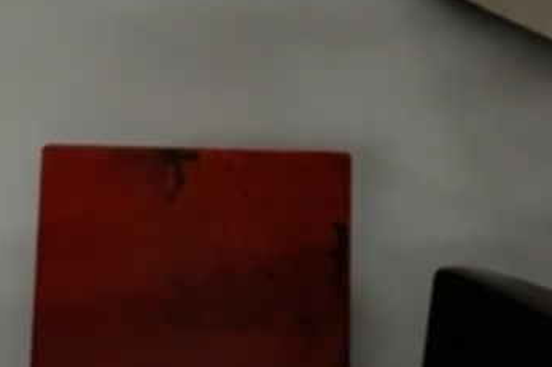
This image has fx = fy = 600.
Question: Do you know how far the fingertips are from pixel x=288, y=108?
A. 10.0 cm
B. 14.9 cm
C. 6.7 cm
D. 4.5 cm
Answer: C

